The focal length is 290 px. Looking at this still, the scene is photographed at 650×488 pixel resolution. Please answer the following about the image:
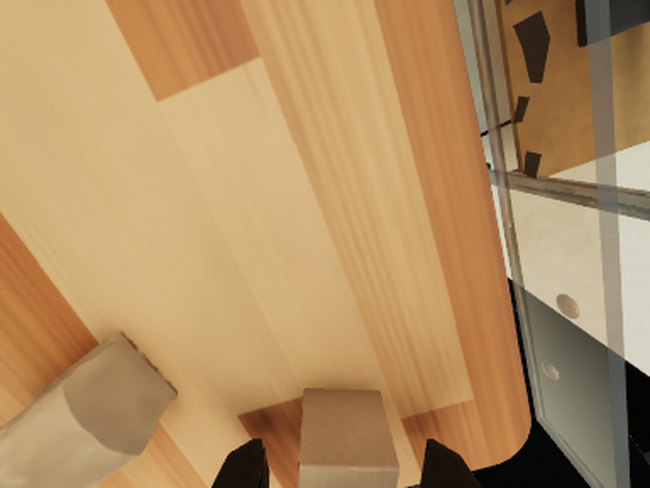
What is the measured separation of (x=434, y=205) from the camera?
0.281ft

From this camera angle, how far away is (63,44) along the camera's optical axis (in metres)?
0.07

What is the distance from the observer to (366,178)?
3.25 inches

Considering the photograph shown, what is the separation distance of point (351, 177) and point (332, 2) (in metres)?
0.04

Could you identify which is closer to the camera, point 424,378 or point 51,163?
point 51,163

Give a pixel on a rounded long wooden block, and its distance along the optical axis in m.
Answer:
[83,438], 0.079 m

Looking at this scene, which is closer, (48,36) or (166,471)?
(48,36)

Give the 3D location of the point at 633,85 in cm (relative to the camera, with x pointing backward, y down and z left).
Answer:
(-40.6, -22.4, -43.8)

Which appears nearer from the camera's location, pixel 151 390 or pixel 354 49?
pixel 354 49

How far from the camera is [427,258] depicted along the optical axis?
9.1 centimetres

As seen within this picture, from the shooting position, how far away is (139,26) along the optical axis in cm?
7.0

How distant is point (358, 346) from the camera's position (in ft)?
0.33

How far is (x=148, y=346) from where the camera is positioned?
0.10m

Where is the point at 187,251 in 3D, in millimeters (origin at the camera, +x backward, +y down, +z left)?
(-89, 2, 43)

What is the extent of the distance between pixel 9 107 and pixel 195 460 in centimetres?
13.8

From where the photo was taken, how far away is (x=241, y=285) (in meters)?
0.09

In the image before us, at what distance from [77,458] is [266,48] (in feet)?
0.41

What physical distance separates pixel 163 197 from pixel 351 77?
0.06m
